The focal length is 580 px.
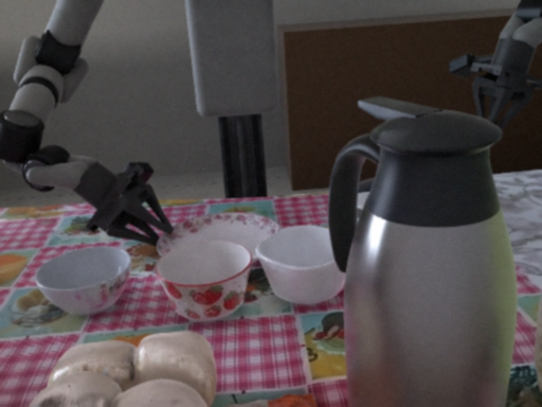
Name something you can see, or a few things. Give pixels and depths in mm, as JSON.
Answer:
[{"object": "strawberry pattern bowl", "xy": [201, 275], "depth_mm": 735}, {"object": "white square bowl", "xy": [297, 250], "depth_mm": 756}, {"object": "steel thermos jug", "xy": [401, 349], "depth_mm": 399}]

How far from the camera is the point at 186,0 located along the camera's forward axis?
1.104m

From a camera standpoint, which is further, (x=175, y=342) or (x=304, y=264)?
(x=304, y=264)

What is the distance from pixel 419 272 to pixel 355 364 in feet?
0.341

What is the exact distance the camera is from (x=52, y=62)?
101.7cm

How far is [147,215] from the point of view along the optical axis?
0.812 m

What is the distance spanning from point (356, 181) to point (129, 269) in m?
0.339

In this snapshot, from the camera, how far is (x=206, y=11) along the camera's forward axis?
3.625 ft

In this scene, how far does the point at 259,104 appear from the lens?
117.7cm

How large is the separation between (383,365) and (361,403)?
0.055 meters

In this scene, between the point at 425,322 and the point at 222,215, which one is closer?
the point at 425,322

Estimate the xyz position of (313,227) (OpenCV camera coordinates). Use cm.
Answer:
(5.6, 3.1, 75.1)

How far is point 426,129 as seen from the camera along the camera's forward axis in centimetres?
37.3

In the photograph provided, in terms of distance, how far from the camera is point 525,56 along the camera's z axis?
2.894ft

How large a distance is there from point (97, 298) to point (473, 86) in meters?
0.656

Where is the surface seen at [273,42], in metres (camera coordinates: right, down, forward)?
(0.005, -0.318, 1.143)

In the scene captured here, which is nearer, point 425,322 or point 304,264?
point 425,322

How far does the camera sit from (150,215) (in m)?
0.818
